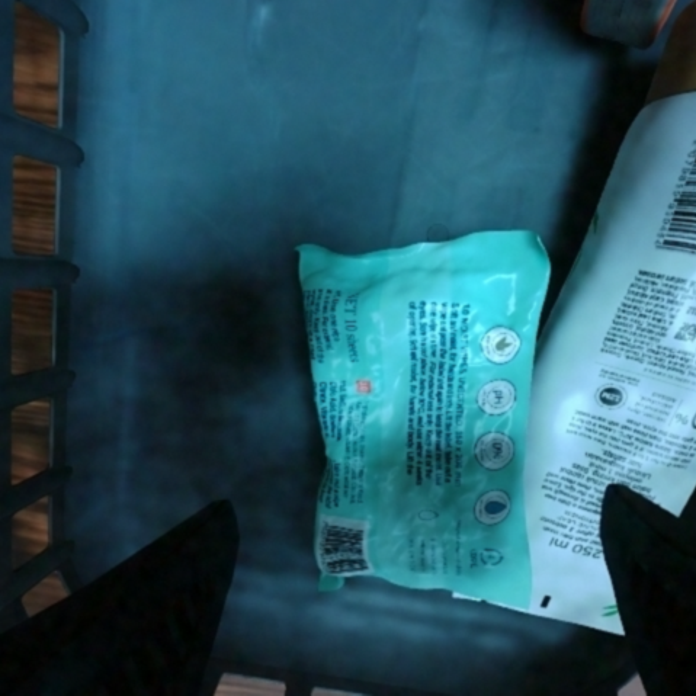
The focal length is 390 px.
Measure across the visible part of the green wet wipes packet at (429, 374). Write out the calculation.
Actual span: about 12.2 cm
Opposite edges: (421, 242), (443, 588)
Span in pixels = sqrt((443 - 421)^2 + (588 - 242)^2) = 347 px
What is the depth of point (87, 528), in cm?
15.1
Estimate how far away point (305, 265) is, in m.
0.131
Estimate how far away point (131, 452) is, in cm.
15.3
